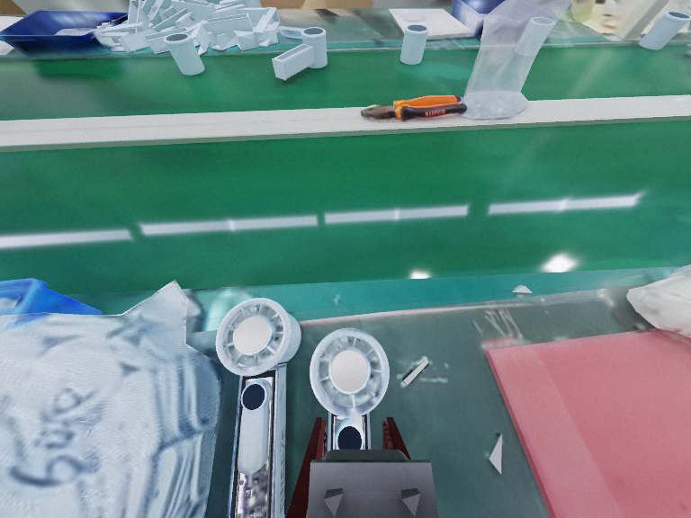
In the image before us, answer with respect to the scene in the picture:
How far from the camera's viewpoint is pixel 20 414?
107 mm

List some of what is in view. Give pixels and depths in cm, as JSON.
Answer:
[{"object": "handheld fan", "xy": [258, 351], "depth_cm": 15.2}, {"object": "housing cup", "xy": [186, 51], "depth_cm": 46.0}, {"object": "dark blue tray", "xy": [22, 33], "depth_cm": 54.3}, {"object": "white rectangular sheet", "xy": [428, 18], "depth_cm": 64.0}, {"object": "clear plastic bag", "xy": [498, 83], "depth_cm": 39.3}]

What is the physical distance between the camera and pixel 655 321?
0.20 meters

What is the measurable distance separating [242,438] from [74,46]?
955 mm

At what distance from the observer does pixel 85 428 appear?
109 millimetres

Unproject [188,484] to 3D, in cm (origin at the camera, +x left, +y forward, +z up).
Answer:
(9.8, 13.2, -14.0)

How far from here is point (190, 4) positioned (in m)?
0.54

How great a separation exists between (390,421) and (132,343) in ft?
0.61

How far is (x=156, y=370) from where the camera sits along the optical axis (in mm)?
153

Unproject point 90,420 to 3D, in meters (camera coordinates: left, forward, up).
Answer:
(0.134, 0.111, -0.085)

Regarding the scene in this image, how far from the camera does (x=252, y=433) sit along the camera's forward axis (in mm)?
142

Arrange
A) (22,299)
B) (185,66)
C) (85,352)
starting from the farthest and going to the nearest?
(185,66), (22,299), (85,352)

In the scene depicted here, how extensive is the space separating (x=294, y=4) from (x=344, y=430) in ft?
4.59

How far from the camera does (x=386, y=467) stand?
47 millimetres

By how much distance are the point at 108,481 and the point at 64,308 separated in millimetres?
179

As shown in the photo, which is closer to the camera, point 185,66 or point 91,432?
point 91,432

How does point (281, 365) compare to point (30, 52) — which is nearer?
point (281, 365)

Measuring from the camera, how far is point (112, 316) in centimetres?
16.1
